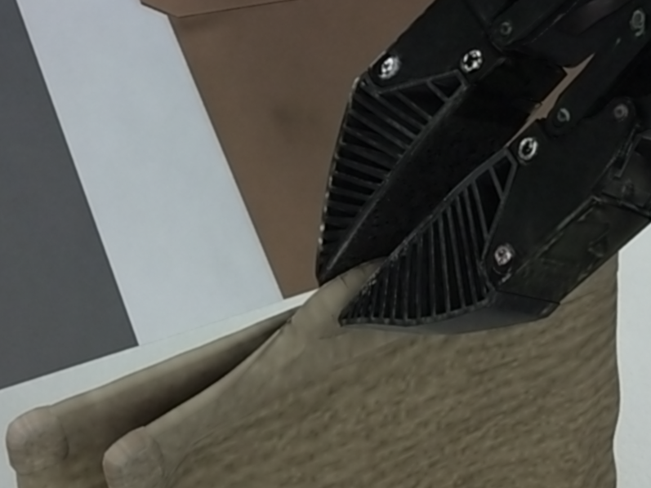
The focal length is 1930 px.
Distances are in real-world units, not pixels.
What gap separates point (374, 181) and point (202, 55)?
153.1 cm

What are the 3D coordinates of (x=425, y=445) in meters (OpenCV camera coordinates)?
(0.028, 0.055, 0.528)

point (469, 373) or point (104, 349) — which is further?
point (104, 349)

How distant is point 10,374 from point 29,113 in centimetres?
30.3

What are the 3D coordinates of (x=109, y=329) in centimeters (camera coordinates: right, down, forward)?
(-20.5, 8.1, 182.3)

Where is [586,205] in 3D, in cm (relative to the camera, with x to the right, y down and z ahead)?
(5.6, -0.8, 41.4)

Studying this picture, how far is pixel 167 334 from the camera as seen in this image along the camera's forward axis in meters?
1.816

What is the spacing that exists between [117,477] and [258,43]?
1556mm

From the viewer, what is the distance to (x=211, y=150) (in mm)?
1929

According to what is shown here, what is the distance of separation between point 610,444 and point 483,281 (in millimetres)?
152

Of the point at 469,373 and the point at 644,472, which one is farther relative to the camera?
the point at 644,472

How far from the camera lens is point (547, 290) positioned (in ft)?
1.437

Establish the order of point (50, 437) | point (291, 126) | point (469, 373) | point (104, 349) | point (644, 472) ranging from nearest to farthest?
1. point (50, 437)
2. point (469, 373)
3. point (644, 472)
4. point (104, 349)
5. point (291, 126)

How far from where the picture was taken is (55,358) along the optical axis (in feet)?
5.930

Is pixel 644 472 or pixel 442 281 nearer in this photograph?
pixel 442 281

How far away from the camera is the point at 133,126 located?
6.392 feet

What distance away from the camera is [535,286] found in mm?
434

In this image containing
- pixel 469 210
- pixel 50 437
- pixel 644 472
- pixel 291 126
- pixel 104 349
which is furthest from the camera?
pixel 291 126

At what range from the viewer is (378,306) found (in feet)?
1.496

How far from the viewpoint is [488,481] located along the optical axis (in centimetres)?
55.4

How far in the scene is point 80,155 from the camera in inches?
76.03

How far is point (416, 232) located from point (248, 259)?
1417 millimetres

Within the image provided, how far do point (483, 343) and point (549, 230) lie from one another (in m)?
0.089
